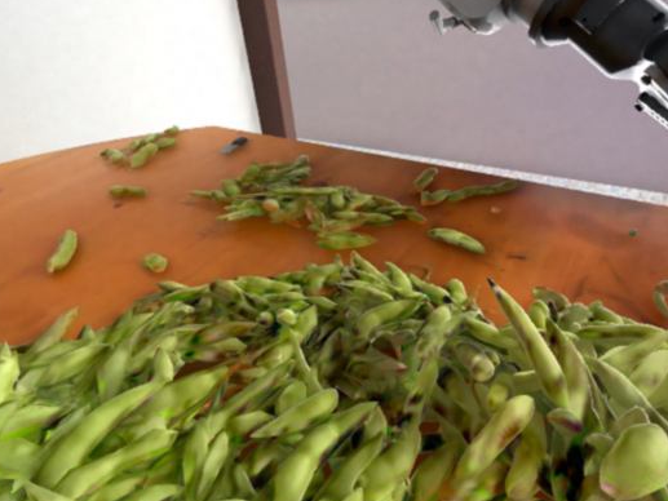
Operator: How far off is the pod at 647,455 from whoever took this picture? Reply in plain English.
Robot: From the viewpoint of this photo, the pod at 647,455 is 154mm away.
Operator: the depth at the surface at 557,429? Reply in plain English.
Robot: The surface at 557,429 sits 174mm from the camera.
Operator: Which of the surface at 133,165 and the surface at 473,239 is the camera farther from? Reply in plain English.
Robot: As for the surface at 133,165 and the surface at 473,239, the farther away is the surface at 133,165.
